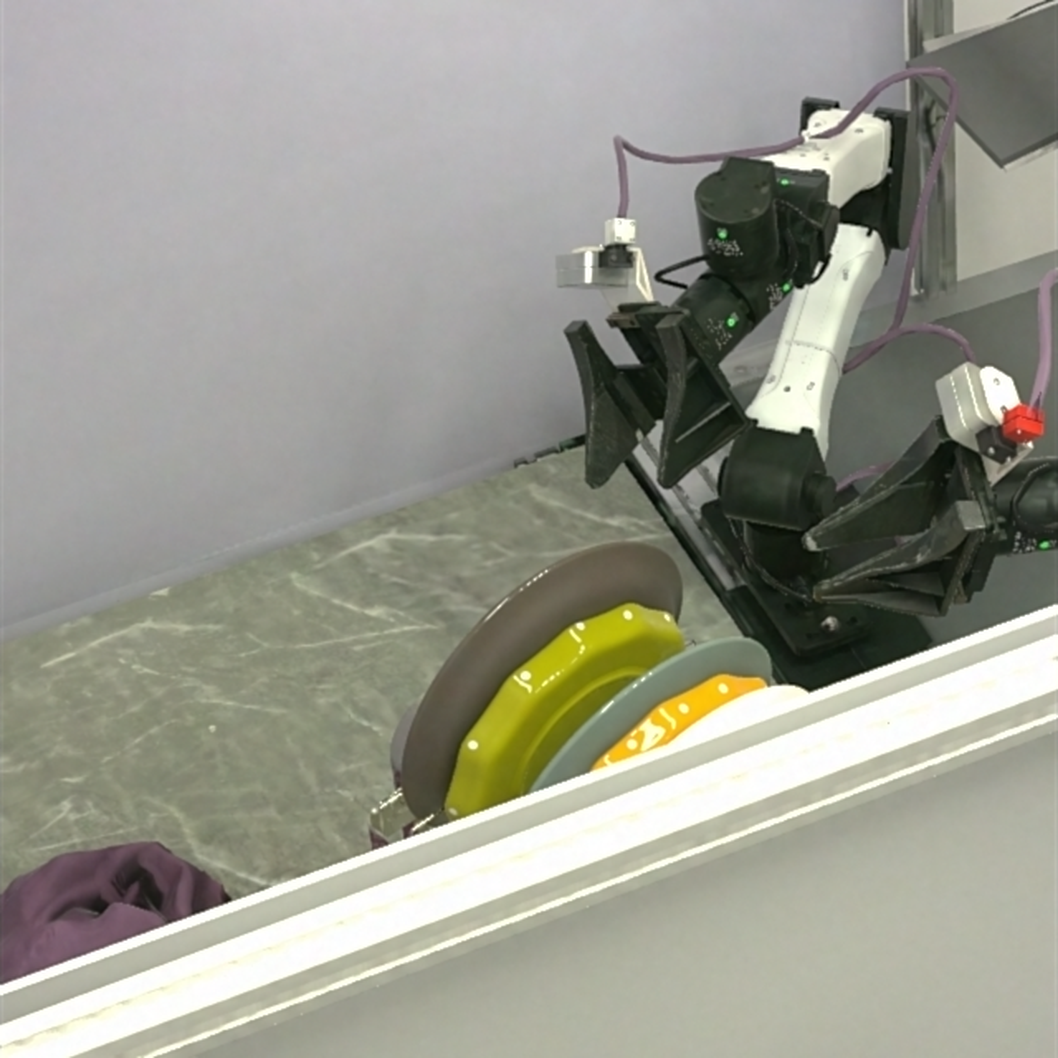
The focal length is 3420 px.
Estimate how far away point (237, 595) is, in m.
2.902
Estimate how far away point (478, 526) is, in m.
2.938
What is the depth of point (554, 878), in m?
1.471
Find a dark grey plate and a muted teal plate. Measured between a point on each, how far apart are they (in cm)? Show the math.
Dark grey plate: pixel (516, 638), depth ≈ 208.9 cm
Muted teal plate: pixel (738, 648), depth ≈ 209.1 cm
Gap in the image plane ≈ 13.5 cm
Depth gap = 209.1 − 208.9 = 0.2 cm
Straight-line distance = √(gap in the image plane² + depth gap²) = √(13.5² + 0.2²) = 13.5 cm
